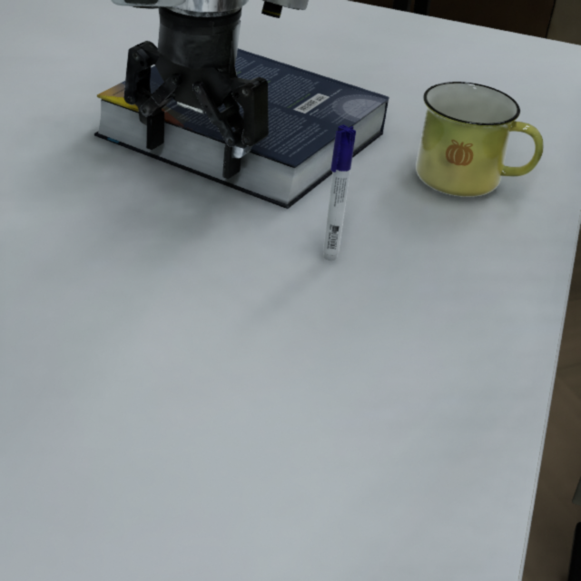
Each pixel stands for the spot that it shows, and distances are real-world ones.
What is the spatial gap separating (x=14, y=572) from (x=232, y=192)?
51.0cm

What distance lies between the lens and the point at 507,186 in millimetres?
1199

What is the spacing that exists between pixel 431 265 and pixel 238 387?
258 mm

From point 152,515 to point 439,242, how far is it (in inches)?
17.43

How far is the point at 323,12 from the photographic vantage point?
1557 millimetres

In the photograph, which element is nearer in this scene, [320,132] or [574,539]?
[320,132]

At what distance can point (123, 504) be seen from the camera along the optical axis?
2.555 feet

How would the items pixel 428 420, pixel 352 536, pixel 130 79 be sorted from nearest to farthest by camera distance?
pixel 352 536 < pixel 428 420 < pixel 130 79

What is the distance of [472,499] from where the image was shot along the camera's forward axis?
813 mm

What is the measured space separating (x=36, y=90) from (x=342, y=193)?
1.471 ft

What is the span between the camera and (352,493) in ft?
2.649

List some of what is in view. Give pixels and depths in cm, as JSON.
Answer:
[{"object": "yellow mug", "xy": [477, 146], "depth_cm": 113.3}, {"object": "white marker", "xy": [337, 182], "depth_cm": 100.3}]

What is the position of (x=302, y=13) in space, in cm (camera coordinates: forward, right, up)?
(154.7, 1.6, 37.1)

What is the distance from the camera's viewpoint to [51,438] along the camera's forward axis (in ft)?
2.709

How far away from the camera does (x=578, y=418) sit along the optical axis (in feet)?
6.674

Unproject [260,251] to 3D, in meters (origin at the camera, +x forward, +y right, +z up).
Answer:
(1.054, -0.028, 0.036)

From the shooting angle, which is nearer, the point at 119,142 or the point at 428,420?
the point at 428,420

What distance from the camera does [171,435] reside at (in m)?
0.840
